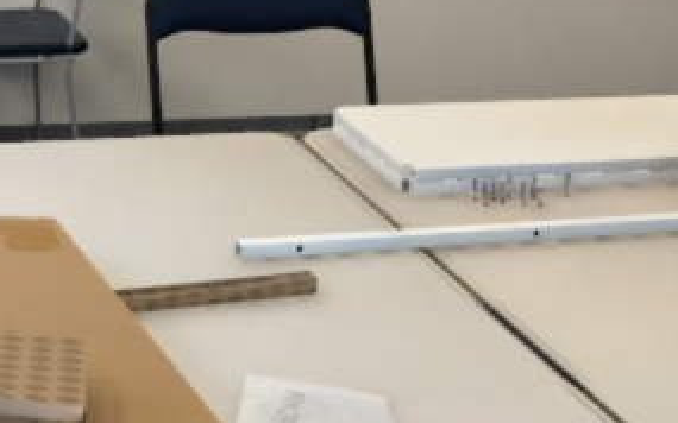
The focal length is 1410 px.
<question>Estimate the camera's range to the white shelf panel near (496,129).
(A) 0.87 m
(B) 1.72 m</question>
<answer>(B)</answer>
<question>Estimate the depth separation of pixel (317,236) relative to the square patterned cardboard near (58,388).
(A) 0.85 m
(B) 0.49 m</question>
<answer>(B)</answer>
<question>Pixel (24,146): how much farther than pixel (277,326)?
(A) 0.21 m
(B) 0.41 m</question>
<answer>(B)</answer>
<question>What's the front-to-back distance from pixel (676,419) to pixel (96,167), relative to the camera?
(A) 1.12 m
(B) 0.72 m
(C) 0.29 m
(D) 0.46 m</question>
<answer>(D)</answer>
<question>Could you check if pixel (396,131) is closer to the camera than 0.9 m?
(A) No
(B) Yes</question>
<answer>(A)</answer>
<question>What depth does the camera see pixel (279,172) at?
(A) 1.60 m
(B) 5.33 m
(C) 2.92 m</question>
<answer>(A)</answer>
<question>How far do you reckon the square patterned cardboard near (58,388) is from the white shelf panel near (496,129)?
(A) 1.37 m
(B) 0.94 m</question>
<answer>(B)</answer>
